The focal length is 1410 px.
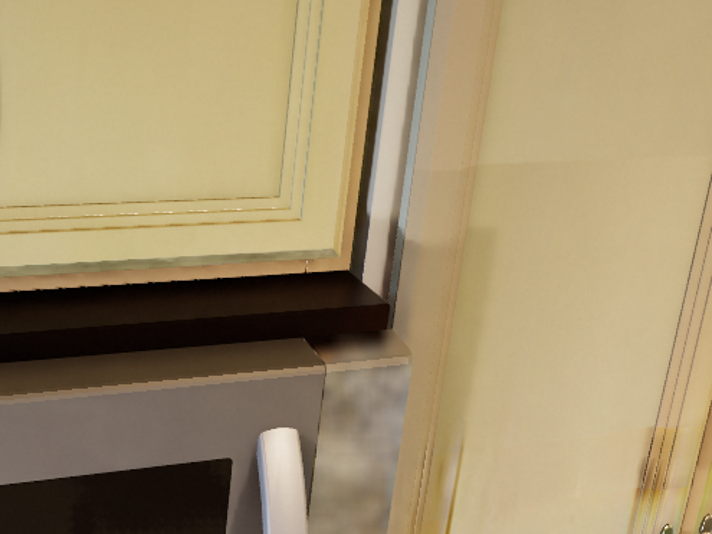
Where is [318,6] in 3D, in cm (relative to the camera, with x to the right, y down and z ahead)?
(-2.6, -17.8, 97.6)

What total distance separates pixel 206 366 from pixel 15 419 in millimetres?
138

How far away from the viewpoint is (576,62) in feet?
3.62

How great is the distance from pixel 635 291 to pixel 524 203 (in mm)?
156

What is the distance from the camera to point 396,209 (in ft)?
3.58

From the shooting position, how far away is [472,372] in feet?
3.84

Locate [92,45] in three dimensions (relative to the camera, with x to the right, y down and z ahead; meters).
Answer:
(-0.172, -0.144, 0.920)

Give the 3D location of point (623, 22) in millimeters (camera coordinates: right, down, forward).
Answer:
(206, -188, 1111)

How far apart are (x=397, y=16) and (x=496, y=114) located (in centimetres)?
11.5

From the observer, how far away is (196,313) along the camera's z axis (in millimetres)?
985

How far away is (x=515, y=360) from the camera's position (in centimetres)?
118.7

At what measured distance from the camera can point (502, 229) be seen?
1130 millimetres

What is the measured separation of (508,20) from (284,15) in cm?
18.5

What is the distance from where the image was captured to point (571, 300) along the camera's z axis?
3.905 feet

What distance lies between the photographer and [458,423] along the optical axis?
1.18 m

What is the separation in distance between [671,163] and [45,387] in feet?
1.86

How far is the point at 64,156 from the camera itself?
3.076ft
